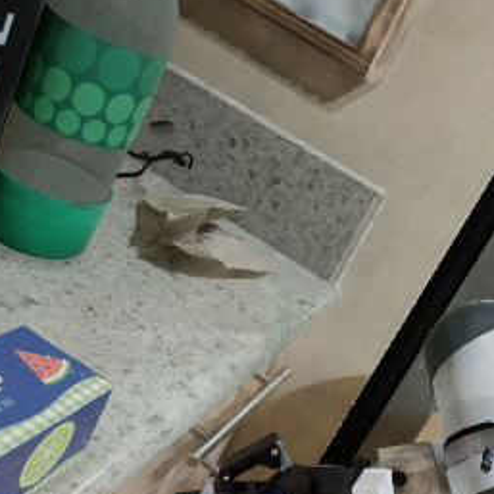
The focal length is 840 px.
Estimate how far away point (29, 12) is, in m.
0.53
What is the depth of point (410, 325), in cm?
86.8
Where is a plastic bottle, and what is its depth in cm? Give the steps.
Pixel: (56, 137)
Edges: (21, 69), (142, 119)
Span in pixels = sqrt((142 - 21)^2 + (119 - 69)^2) = 131 px
Real span ≈ 8.3 cm
Distance = focal length * real span / span in pixels = 840 * 8.3 / 131 = 53.2 cm
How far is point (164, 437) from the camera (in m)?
0.50
